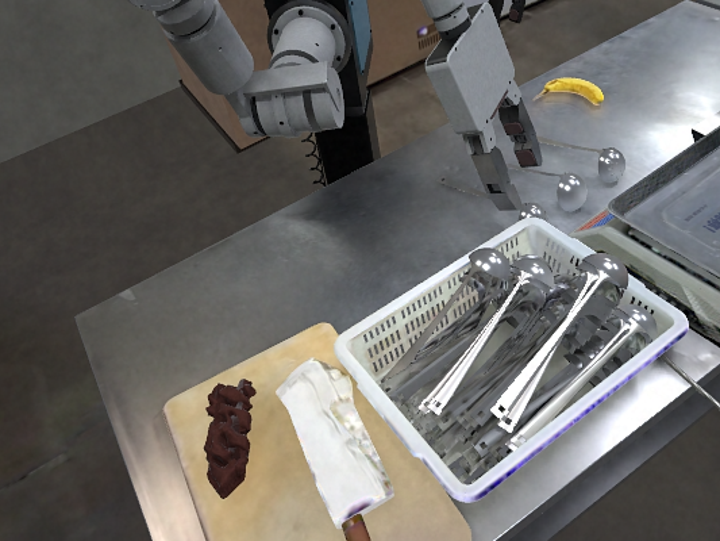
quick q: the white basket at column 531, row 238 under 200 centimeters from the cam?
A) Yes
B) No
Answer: A
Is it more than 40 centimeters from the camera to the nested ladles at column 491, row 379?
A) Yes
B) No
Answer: A
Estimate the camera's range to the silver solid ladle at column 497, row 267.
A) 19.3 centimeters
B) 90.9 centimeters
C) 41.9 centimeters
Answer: B
